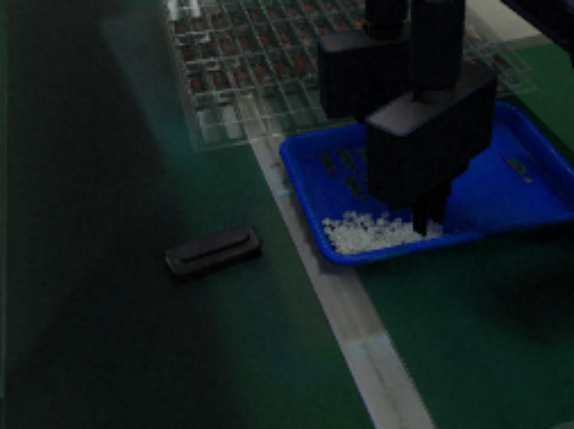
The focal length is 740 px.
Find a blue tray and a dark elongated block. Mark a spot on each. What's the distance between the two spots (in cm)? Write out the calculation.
Blue tray: pixel (529, 205), depth ≈ 88.8 cm
Dark elongated block: pixel (237, 244), depth ≈ 82.8 cm
Gap in the image plane ≈ 34.8 cm
Depth gap = 88.8 - 82.8 = 6.0 cm
Straight-line distance = sqrt(gap in the image plane^2 + depth gap^2) = sqrt(34.8^2 + 6.0^2) = 35.3 cm
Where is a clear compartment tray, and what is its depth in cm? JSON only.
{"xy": [203, 110], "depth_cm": 107.0}
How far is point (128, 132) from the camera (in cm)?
104.6
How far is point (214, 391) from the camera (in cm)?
70.4
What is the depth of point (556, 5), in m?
0.57
